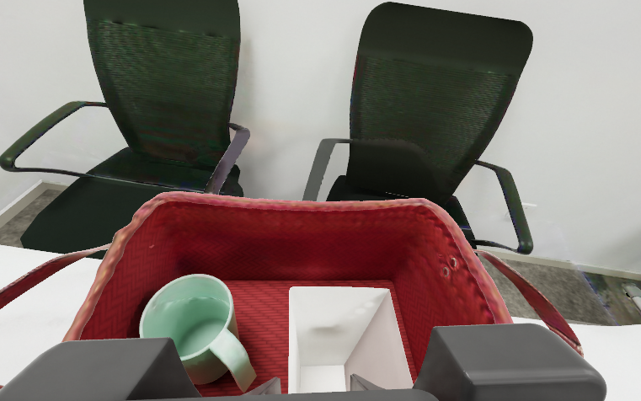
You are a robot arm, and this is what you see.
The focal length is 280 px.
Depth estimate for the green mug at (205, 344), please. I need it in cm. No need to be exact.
36 centimeters
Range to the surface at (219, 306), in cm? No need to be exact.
35 centimeters
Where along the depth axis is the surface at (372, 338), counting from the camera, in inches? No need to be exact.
11 inches
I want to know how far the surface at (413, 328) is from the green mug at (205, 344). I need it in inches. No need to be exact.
11 inches
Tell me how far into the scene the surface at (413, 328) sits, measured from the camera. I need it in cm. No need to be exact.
39 centimeters
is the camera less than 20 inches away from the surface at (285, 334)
yes
